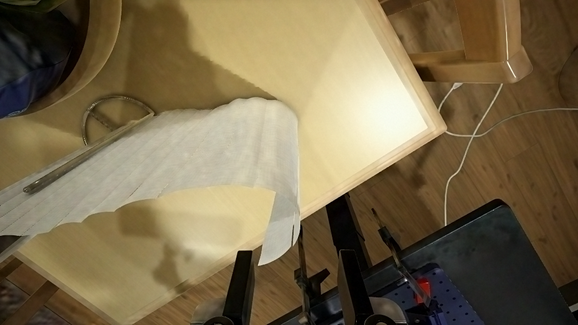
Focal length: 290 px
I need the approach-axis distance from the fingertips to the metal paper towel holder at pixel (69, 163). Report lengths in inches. 5.1 in
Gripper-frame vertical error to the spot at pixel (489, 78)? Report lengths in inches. 2.4 in up
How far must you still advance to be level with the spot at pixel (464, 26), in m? 0.251 m
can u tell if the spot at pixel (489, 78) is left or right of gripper Right
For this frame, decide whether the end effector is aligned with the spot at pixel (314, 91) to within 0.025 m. No
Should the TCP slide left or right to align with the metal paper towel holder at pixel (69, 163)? Left
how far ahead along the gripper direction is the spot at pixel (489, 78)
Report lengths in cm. 23.5 cm
